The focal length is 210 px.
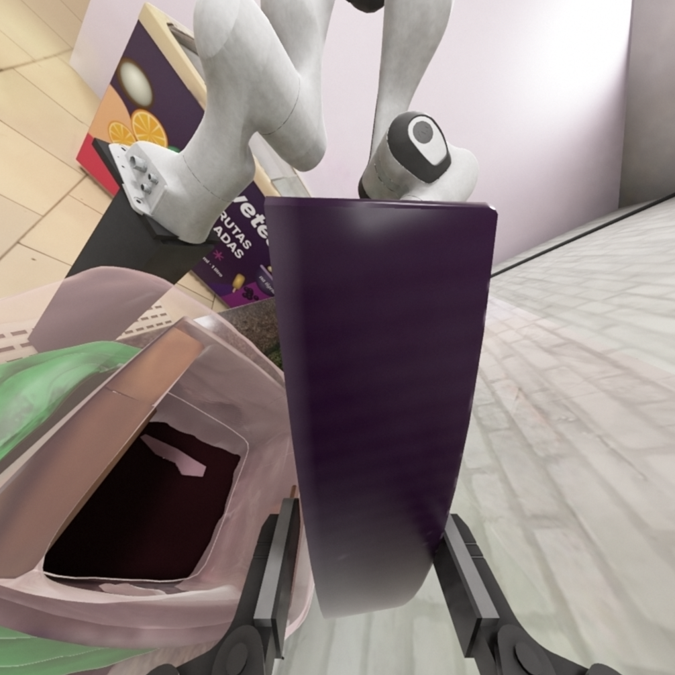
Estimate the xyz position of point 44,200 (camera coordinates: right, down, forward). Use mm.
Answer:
(-1418, -665, 1034)

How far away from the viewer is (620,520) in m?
0.264

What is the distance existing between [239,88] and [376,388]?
48.4 cm

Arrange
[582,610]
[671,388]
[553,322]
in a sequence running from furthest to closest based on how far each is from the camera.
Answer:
[553,322] → [671,388] → [582,610]

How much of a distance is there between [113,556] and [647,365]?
0.883 metres

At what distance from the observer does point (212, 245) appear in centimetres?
59.1

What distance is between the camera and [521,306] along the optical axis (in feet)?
3.016

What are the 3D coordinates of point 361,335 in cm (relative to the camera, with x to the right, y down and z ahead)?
(0.6, 0.0, 5.0)

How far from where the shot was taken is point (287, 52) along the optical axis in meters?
0.368

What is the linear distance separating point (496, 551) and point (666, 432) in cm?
31.2

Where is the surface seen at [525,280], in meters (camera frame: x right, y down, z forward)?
(1.045, -0.317, 1.181)

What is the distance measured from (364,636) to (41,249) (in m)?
1.722

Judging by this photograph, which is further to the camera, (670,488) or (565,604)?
(670,488)

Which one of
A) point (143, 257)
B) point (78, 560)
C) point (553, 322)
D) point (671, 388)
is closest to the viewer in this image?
point (78, 560)

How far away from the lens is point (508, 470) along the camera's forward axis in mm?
375

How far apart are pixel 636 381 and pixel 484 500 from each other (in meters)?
0.377

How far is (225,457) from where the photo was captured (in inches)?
13.64

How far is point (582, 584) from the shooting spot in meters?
0.237

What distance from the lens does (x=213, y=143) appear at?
379 mm

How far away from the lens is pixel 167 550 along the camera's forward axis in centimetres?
25.4

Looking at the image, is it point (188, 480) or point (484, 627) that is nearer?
point (484, 627)

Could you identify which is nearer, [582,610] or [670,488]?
[582,610]

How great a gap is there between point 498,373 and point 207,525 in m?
0.732
